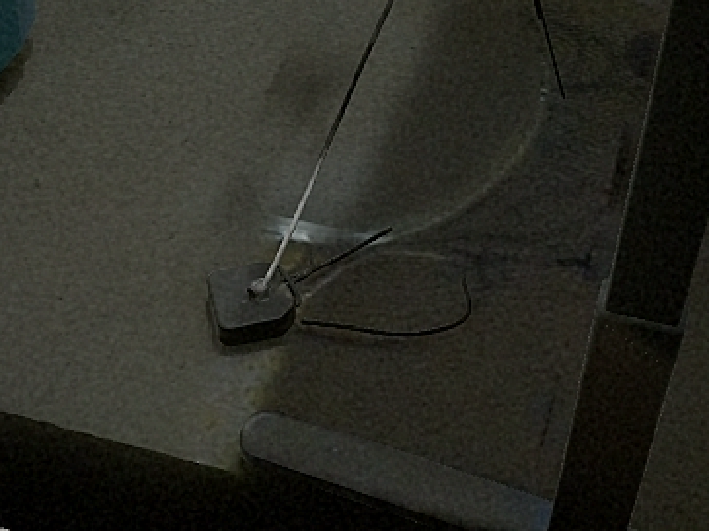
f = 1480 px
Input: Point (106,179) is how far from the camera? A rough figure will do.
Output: about 2.0 metres
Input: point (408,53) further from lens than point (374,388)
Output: yes
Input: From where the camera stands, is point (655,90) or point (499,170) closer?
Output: point (655,90)
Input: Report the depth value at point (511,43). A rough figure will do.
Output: about 2.2 metres
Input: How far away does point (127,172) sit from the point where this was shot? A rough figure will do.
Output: about 2.0 metres
